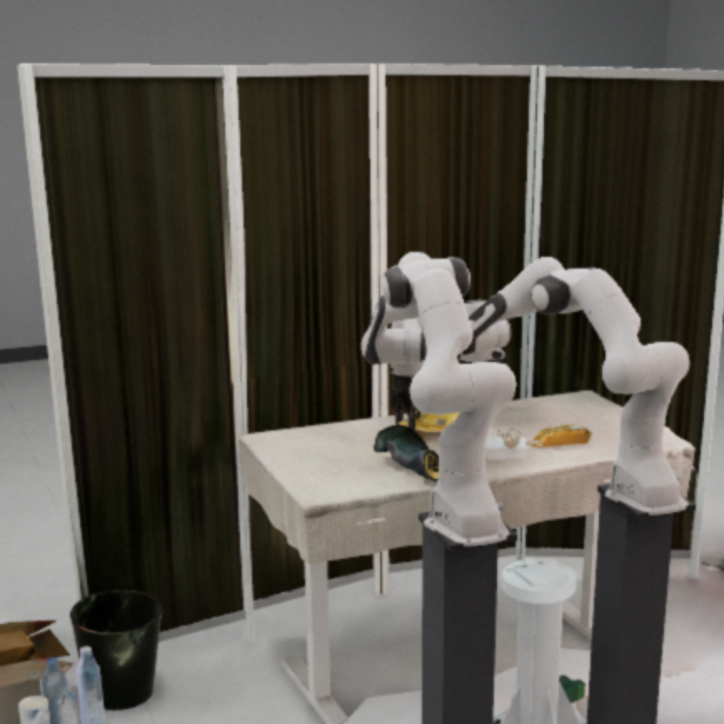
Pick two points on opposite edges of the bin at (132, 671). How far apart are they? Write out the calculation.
Real size ~ 34.7 cm
Edge pixels: (115, 590), (115, 710)
Apparent size = 710 - 590 = 120 px
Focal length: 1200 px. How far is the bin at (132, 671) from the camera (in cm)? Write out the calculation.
Depth = focal length * real size / apparent size = 1200 * 34.7 / 120 = 347.0 cm
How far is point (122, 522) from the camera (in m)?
3.499
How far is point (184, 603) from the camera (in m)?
3.672
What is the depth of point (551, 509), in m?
3.333
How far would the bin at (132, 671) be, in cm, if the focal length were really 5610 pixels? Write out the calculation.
Depth = focal length * real size / apparent size = 5610 * 34.7 / 120 = 1622.2 cm
